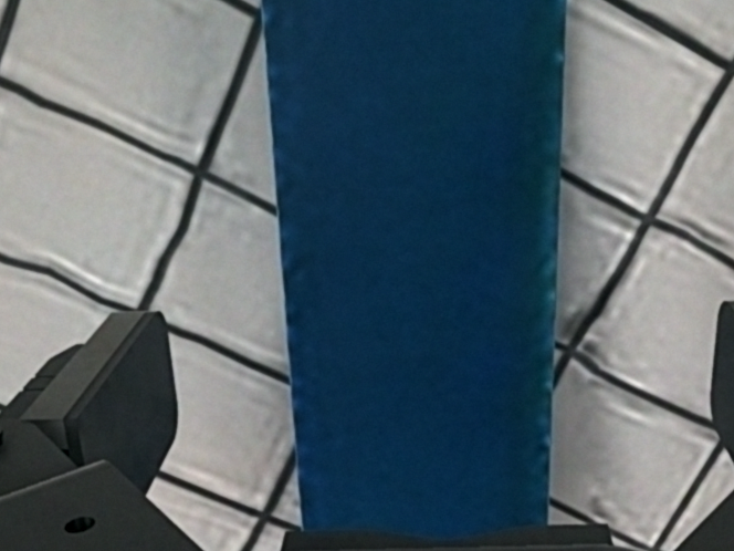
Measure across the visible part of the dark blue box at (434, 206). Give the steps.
Real size ≈ 5.3 cm
Edge pixels: (276, 209), (559, 204)
Size in pixels = √((559 - 276)² + (209 - 204)²) = 283 px
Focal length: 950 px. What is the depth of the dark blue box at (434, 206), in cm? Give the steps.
Depth = focal length · real size / size in pixels = 950 · 5.3 / 283 = 17.8 cm
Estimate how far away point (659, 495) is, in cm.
24.1
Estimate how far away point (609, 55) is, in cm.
20.4
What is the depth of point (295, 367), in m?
0.19
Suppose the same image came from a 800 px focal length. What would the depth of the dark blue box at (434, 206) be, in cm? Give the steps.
Depth = focal length · real size / size in pixels = 800 · 5.3 / 283 = 15.0 cm
